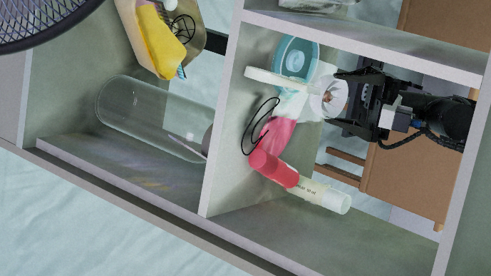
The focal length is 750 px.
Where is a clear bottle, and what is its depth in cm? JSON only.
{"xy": [167, 111], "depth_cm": 130.6}
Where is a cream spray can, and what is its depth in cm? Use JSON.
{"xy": [306, 184], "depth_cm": 123.9}
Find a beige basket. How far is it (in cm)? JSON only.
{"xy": [123, 6], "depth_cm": 134.2}
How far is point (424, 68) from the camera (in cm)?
88.9
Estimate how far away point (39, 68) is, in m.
1.276
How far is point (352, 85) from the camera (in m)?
1.593
